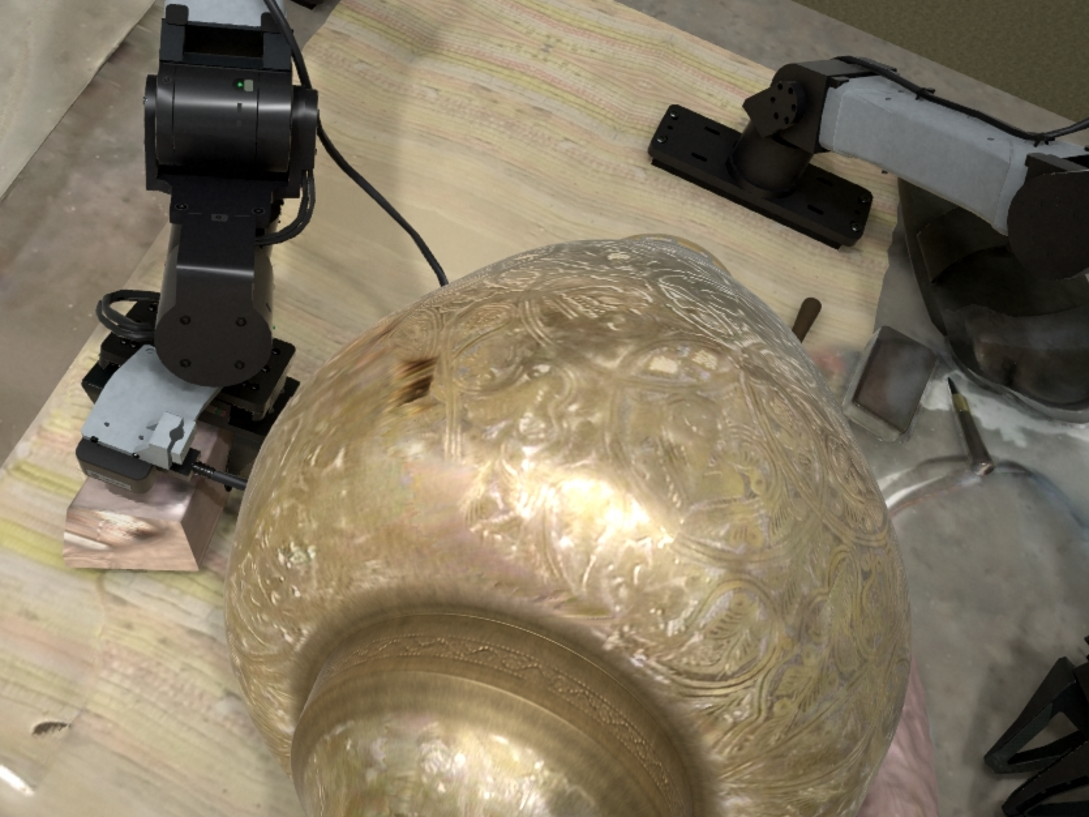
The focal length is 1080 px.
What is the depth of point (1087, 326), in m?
0.919
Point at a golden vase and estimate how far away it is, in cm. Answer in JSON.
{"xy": [504, 584], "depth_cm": 39.7}
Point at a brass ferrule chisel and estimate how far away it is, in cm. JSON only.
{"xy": [976, 452], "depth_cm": 82.7}
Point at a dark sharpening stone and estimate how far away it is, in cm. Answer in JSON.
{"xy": [892, 388], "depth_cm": 84.2}
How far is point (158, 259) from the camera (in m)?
0.819
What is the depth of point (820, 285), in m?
0.919
